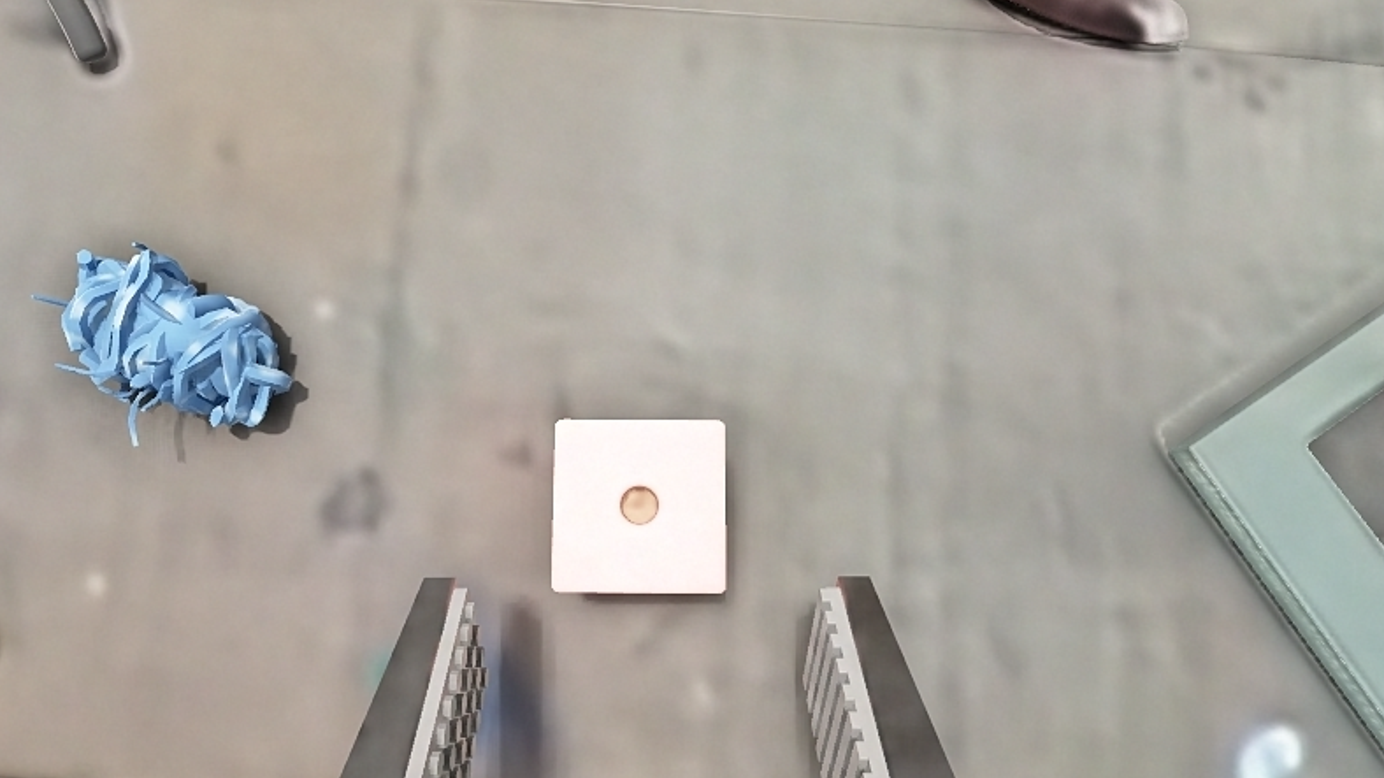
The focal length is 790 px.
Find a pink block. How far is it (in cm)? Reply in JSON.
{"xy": [636, 490], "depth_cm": 14.0}
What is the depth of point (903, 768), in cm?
9.4
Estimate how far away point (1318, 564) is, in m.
0.155
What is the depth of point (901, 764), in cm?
9.4
